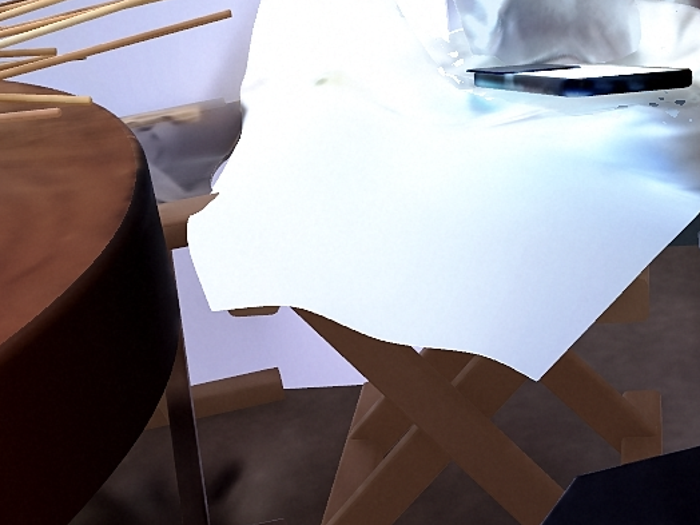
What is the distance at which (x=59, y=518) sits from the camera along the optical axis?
0.259 metres

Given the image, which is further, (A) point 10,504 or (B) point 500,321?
(B) point 500,321

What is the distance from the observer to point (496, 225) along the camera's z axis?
1.796 ft

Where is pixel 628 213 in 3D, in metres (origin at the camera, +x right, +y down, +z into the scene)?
(0.133, -0.024, 0.571)

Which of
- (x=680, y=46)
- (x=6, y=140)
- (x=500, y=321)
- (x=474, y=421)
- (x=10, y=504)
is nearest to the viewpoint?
(x=10, y=504)

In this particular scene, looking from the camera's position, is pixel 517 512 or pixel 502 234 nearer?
pixel 502 234

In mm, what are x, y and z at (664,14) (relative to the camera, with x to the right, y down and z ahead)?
(205, -162, 783)

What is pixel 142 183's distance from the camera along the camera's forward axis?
1.092ft

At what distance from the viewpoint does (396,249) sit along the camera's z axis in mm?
547

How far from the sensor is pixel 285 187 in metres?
0.639

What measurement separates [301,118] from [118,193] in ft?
1.356

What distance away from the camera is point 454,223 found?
1.823ft

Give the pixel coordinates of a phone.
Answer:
(584, 76)

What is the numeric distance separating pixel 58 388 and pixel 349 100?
0.504 m

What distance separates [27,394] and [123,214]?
0.244 ft

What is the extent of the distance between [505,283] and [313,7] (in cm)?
37.9

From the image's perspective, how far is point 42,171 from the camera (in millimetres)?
357

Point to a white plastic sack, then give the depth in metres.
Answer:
(364, 167), 0.649 metres

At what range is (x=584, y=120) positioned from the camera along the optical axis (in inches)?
26.35
